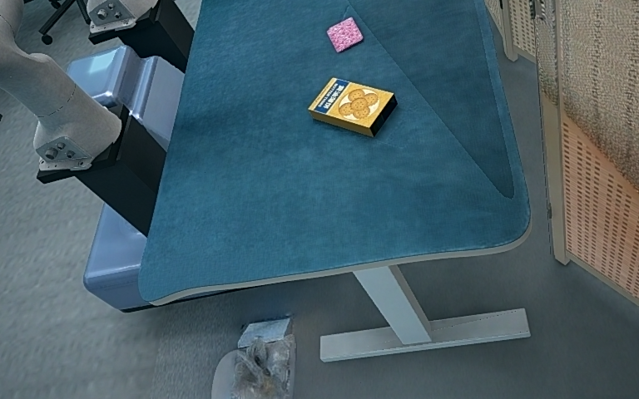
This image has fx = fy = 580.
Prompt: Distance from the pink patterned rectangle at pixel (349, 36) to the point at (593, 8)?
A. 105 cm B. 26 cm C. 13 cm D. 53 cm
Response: D

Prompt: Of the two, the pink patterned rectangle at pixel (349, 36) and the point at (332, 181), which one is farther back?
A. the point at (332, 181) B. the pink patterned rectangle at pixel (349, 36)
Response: B

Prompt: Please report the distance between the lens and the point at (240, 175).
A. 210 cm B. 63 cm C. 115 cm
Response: C

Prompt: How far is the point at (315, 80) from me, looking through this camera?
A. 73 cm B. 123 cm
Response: B

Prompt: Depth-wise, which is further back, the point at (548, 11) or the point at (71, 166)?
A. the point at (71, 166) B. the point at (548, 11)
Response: A

